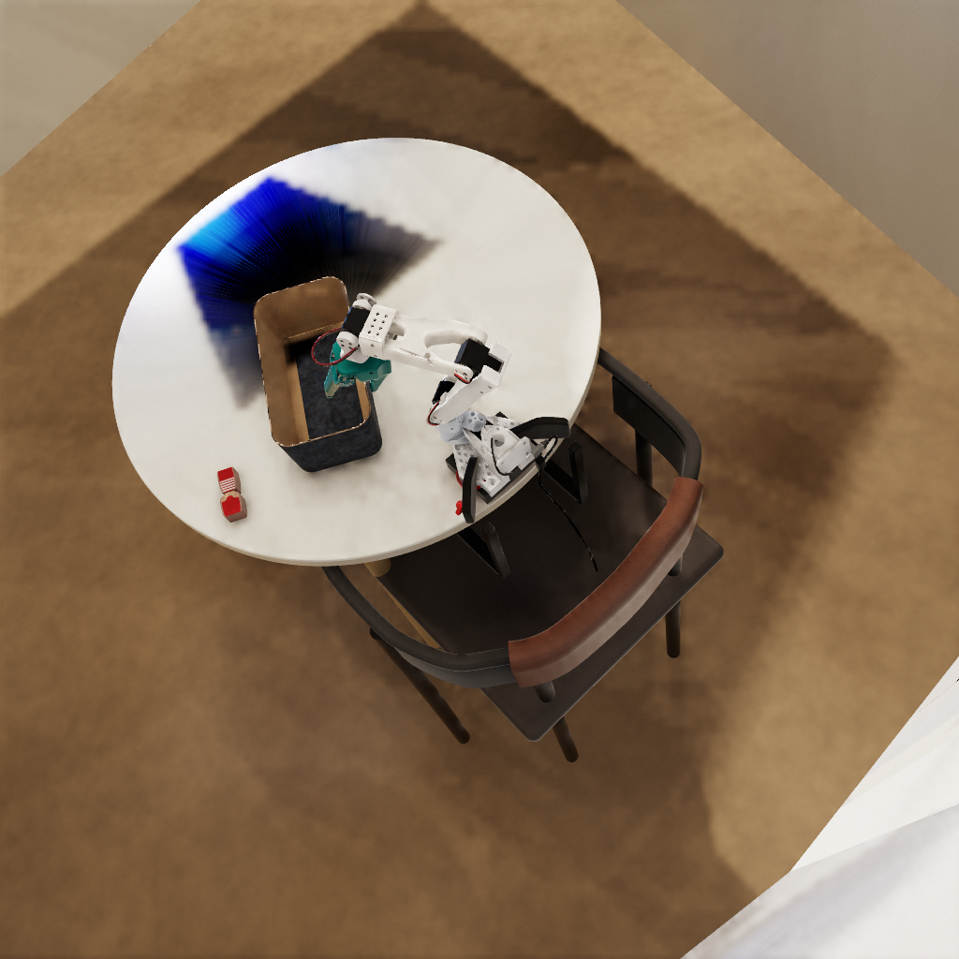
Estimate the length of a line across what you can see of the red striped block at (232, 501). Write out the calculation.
Actual size ≈ 7.5 cm
Edge pixels: (224, 469), (237, 520)
Apparent size = √((237 − 224)² + (520 − 469)²) = 53 px
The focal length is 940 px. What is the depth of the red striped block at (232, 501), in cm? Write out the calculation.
Distance from the camera = focal length × actual size ÷ apparent size = 940 × 7.5 ÷ 53 = 133.0 cm
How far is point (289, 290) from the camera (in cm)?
131.2
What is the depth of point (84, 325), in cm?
243.3
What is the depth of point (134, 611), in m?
2.06
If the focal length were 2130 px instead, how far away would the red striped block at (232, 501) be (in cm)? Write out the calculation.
Distance from the camera = focal length × actual size ÷ apparent size = 2130 × 7.5 ÷ 53 = 301.4 cm
